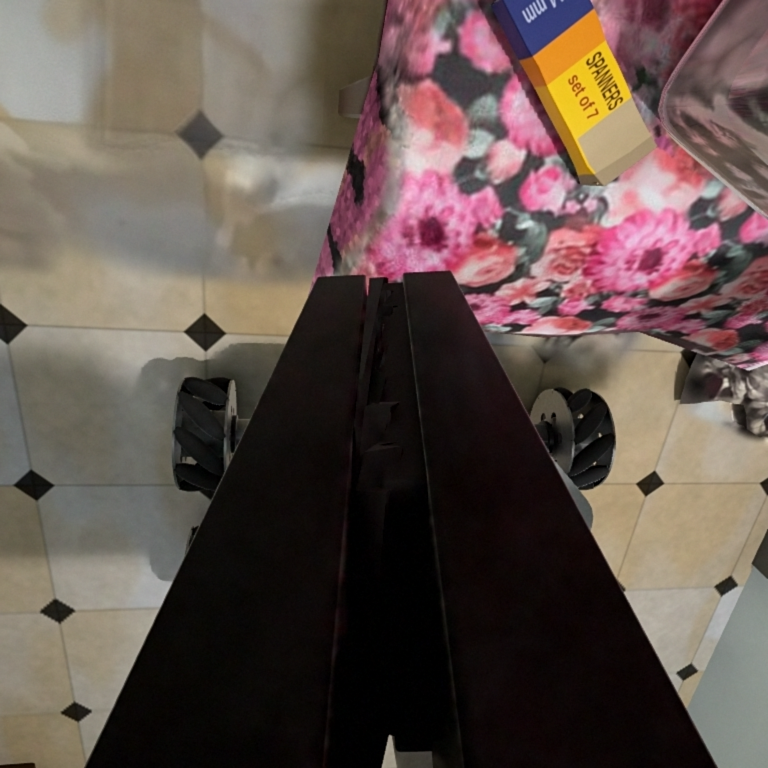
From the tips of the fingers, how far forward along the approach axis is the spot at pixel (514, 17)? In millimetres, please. Estimated 255 mm.
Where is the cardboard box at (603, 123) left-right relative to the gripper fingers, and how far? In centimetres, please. 11.7 cm right to line up with the cardboard box at (603, 123).
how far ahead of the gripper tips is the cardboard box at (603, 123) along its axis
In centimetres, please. Roughly 26.3 cm.
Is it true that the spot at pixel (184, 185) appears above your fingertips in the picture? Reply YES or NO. YES.
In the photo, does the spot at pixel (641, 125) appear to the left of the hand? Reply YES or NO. NO.
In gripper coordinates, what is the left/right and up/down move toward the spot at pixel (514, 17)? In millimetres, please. Aligning the claw with the spot at pixel (514, 17) in the tool frame takes 64 mm right and 72 mm up.
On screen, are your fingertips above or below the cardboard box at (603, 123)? The fingertips appear below the cardboard box at (603, 123) in the photo.
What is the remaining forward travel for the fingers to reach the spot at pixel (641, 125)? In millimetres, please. About 265 mm along the axis.
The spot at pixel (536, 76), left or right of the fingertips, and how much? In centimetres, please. 8.0 cm right, roughly.
